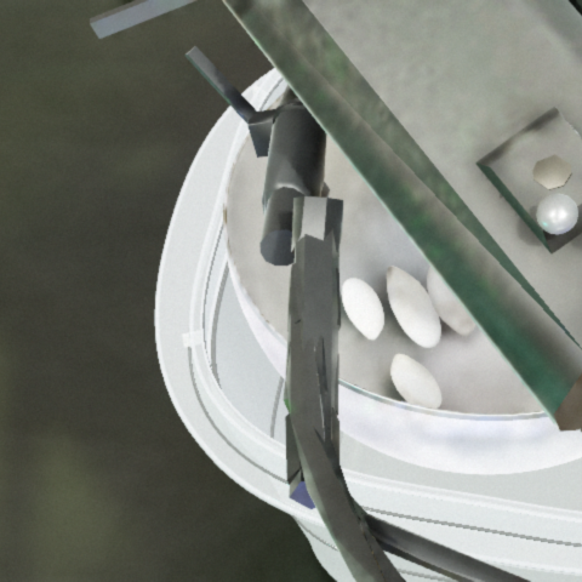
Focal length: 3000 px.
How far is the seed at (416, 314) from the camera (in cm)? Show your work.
Real size ≈ 2.3 cm
Edges: (391, 265), (432, 346)
Size in the image = √((432 - 391)² + (346 - 265)²) = 91 px
Distance = focal length × real size / size in the image = 3000 × 2.3 / 91 = 75.8 cm
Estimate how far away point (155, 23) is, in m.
0.872
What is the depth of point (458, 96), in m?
0.477
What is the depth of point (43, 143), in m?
0.845
